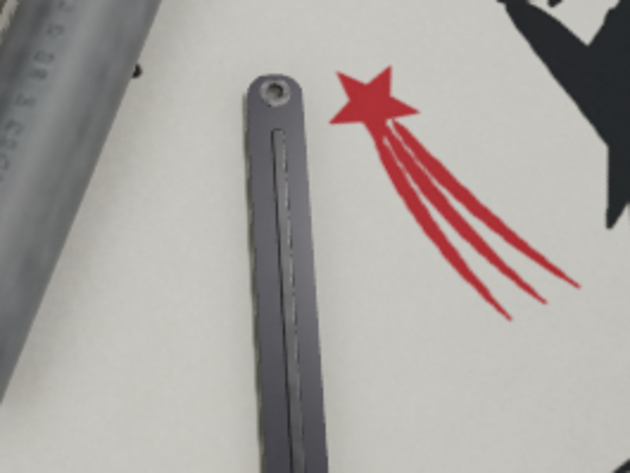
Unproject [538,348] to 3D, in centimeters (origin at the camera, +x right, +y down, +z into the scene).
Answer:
(3.5, 1.7, 18.7)

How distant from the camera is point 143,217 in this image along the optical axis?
0.591 feet

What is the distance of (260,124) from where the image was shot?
0.185 meters

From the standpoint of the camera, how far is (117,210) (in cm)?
18.0

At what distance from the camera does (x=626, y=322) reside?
191 mm

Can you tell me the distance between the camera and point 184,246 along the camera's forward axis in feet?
0.591

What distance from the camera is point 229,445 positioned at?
0.174 meters

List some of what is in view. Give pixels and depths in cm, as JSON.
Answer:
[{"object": "black strip", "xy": [279, 276], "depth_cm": 17.9}]

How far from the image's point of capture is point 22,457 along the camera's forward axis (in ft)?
0.549

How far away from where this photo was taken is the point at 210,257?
18.1 centimetres

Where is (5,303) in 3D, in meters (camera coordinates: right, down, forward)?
(-0.044, 0.010, 0.153)
